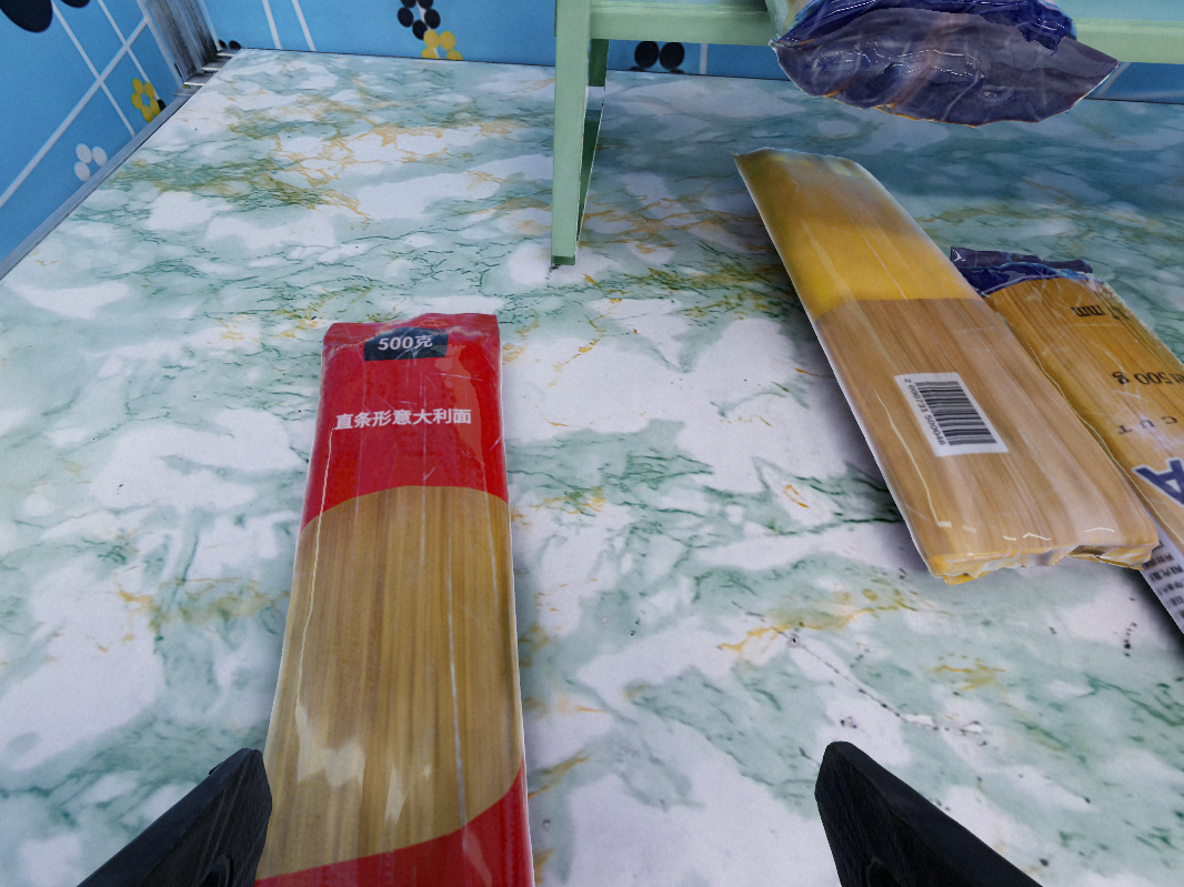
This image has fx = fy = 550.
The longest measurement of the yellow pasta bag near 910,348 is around 24.3 centimetres.
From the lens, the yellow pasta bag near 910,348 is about 22.6 centimetres away.
